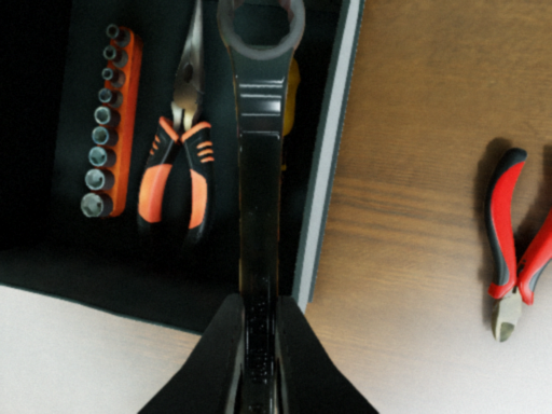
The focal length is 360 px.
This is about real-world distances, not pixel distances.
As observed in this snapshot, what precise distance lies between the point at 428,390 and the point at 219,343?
21.0 centimetres

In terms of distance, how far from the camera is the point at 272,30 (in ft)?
0.739

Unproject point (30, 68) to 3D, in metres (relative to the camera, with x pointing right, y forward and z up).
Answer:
(-0.153, 0.225, 0.086)

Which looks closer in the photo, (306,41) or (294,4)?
(294,4)

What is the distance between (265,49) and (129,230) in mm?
207

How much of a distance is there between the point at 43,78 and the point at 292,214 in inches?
7.29

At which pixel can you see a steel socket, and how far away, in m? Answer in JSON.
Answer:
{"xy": [94, 207], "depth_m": 0.235}

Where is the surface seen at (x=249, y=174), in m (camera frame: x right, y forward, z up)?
(-0.006, 0.087, 0.008)

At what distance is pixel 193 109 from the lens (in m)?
0.223

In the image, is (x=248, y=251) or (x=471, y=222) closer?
(x=248, y=251)

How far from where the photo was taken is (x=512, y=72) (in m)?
0.207

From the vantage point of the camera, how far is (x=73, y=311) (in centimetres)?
26.7

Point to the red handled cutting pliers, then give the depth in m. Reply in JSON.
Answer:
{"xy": [512, 281], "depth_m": 0.202}

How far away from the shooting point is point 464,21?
21.0 cm

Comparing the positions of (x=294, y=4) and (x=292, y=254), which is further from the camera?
(x=292, y=254)

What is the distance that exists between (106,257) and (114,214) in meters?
0.031

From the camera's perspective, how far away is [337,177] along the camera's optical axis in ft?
0.748

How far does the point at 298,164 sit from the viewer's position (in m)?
0.227

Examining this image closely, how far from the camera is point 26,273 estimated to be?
19.7 centimetres
